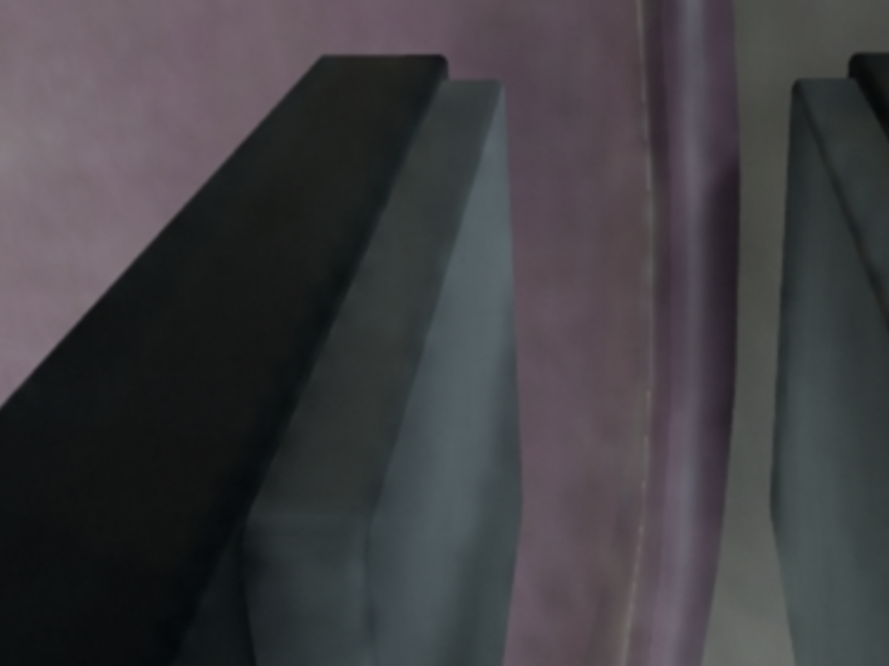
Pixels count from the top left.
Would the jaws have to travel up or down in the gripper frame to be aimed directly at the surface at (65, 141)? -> down
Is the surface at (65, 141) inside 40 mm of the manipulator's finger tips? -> no
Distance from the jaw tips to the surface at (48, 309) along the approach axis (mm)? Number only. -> 80
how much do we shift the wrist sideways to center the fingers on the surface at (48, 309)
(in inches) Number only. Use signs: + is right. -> -3.0
